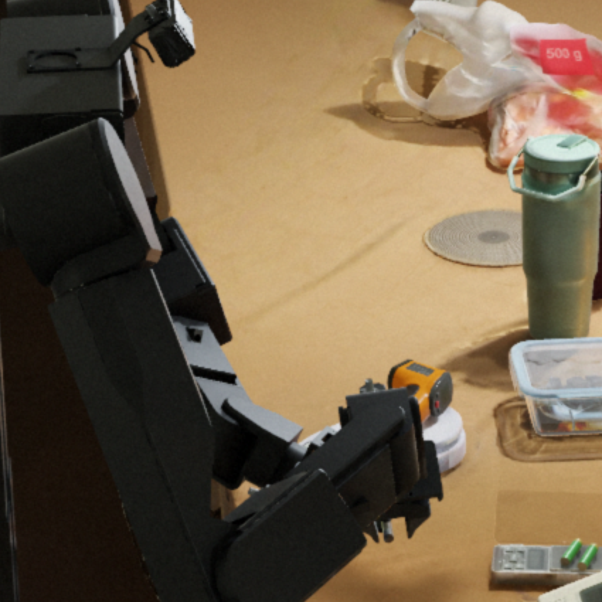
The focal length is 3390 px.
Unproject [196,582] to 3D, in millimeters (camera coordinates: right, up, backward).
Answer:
(-89, -240, -2882)

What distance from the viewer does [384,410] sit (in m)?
3.101

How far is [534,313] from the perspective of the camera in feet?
13.034

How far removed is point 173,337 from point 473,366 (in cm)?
104.6

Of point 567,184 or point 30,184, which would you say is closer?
point 30,184

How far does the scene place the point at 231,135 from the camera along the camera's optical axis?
15.168ft

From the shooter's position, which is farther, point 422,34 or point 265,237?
point 422,34

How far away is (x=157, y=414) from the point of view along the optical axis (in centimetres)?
289.7

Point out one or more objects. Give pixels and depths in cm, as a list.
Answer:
- white carrier bag (500,74): 455.7 cm

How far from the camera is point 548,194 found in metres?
3.888

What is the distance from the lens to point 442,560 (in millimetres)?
3505

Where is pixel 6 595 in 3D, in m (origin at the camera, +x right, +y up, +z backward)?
(-0.283, -0.283, -3.260)

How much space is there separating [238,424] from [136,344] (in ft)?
1.445

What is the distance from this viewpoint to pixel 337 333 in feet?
13.201

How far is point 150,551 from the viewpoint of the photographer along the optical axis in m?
2.914

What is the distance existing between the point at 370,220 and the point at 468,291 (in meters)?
0.257

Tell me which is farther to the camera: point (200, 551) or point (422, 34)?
point (422, 34)

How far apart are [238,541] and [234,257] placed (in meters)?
1.381
